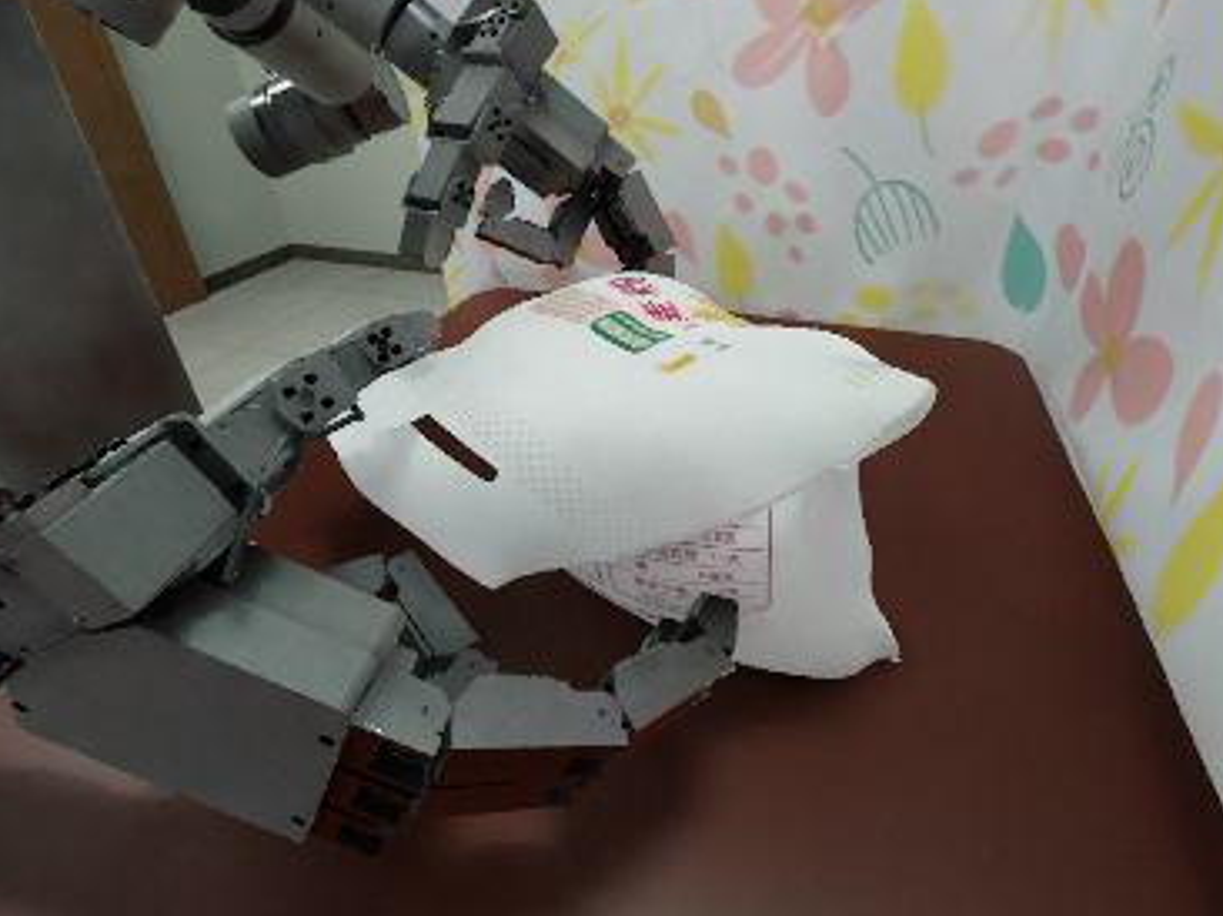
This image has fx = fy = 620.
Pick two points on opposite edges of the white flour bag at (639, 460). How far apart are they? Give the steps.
Actual size ≈ 17.0 cm
Opposite edges: (599, 594), (691, 289)
Apparent size = √((691 - 599)² + (594 - 289)²) = 319 px
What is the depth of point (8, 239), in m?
0.389
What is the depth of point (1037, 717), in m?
0.291
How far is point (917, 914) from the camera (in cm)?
22.9
